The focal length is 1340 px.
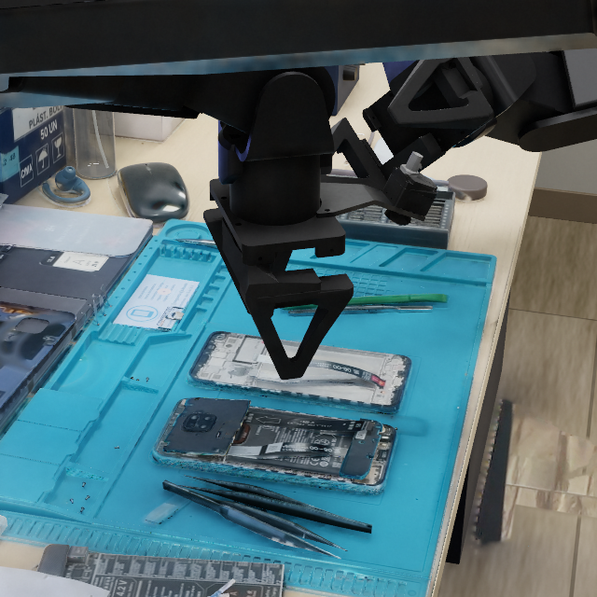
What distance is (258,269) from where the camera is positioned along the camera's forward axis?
0.803m

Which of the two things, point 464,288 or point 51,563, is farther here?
point 464,288

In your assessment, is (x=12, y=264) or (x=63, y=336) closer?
(x=63, y=336)

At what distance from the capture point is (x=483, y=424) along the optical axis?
6.918 feet

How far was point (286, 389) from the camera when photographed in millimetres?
994

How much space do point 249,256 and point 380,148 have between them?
610mm

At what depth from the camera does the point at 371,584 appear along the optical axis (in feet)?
2.665

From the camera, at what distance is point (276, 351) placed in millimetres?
837

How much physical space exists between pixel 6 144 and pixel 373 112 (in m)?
0.369

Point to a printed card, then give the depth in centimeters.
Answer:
(140,307), 109.9 centimeters

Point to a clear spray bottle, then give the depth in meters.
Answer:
(88,156), 1.315 meters

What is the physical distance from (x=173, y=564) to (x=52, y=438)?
157 mm

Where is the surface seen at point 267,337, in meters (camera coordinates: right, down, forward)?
(-0.019, 0.024, 0.825)

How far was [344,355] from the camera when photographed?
1037mm

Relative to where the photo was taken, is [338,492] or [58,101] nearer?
[58,101]

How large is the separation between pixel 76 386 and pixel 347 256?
0.988 ft

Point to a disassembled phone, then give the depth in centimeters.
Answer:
[277, 448], 90.9 centimeters

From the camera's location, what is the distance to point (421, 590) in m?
0.806

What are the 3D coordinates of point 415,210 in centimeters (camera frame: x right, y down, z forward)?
(7.5, -5.7, 86.1)

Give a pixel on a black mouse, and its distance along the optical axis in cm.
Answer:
[162,182], 126.1 cm

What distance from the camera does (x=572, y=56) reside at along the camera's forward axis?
3.607 ft
